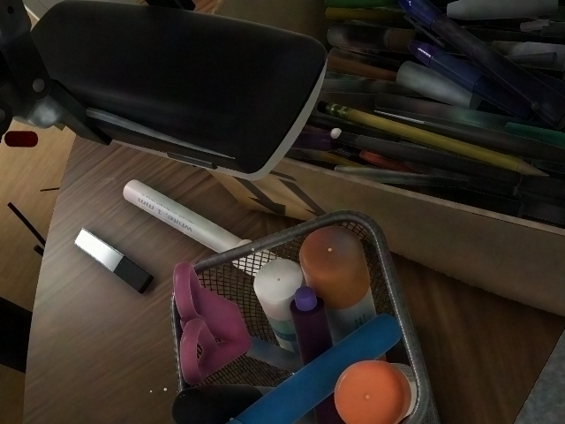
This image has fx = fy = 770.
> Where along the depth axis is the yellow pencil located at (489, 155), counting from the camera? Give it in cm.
37.1 centimeters
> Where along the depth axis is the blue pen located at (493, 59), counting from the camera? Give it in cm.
39.2 centimeters
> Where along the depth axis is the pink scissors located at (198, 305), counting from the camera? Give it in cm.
32.2 centimeters
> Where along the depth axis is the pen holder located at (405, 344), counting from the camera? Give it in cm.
28.8 centimeters
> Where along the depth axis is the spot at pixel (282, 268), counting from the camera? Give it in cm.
33.7 centimeters
